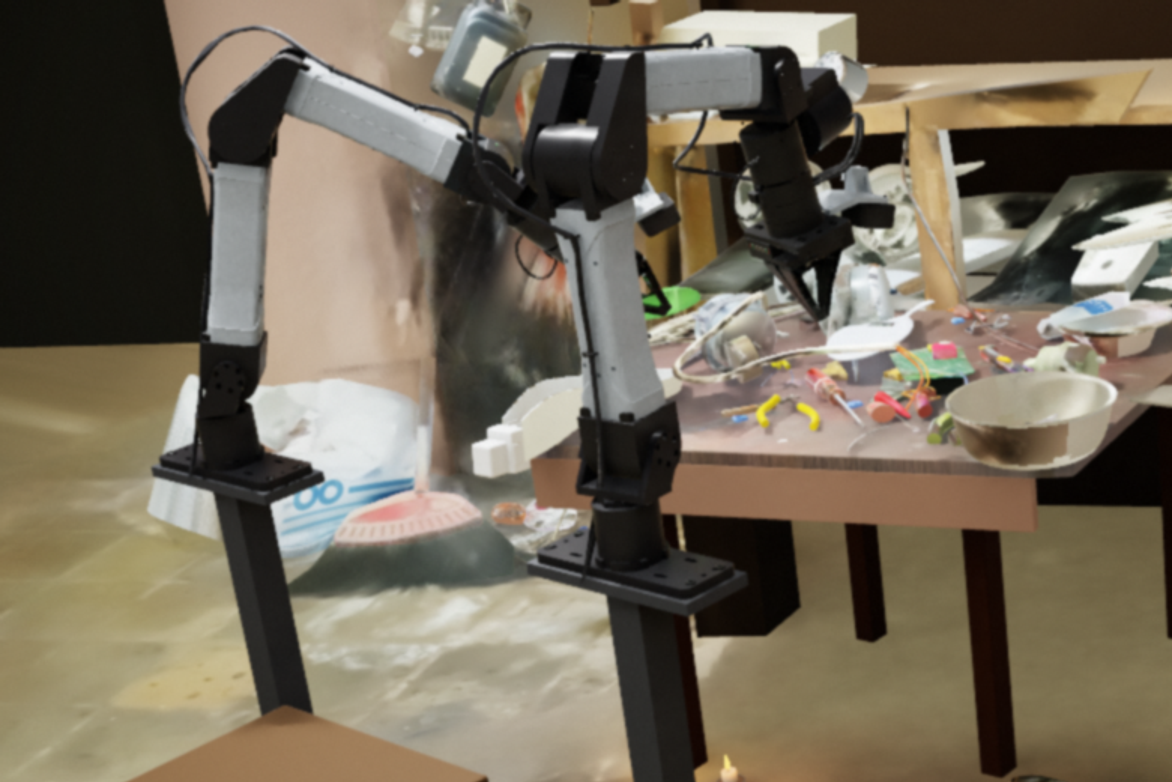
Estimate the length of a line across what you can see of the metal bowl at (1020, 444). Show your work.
True size ≈ 15.3 cm
Edges: (954, 425), (1110, 416)
Apparent size = √((1110 - 954)² + (425 - 416)²) = 156 px
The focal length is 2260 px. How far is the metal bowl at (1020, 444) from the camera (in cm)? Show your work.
Depth = focal length × true size / apparent size = 2260 × 15.3 / 156 = 221.7 cm
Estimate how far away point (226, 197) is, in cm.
234.8
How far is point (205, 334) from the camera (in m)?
2.396
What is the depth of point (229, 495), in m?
2.435
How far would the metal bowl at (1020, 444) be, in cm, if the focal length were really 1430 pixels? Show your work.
Depth = focal length × true size / apparent size = 1430 × 15.3 / 156 = 140.2 cm
